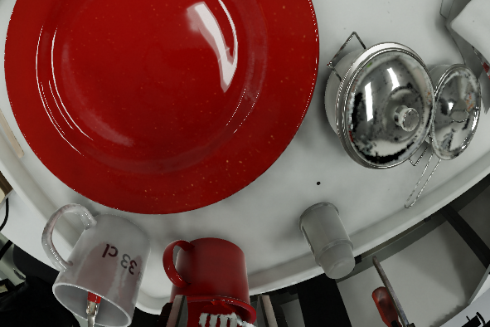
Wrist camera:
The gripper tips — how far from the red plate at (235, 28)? 0.191 m
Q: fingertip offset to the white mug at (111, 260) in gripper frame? left: 0.099 m; up: 0.004 m; forward: 0.044 m
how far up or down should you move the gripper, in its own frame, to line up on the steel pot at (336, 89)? up: 0.145 m
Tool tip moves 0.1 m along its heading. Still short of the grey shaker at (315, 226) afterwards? no
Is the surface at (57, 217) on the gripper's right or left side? left
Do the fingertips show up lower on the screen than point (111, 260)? yes
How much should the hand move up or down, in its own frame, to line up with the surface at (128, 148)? up: 0.100 m
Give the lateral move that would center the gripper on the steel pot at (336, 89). right: 0.081 m
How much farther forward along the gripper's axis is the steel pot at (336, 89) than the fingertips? 0.030 m
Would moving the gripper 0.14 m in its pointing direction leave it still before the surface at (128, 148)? no
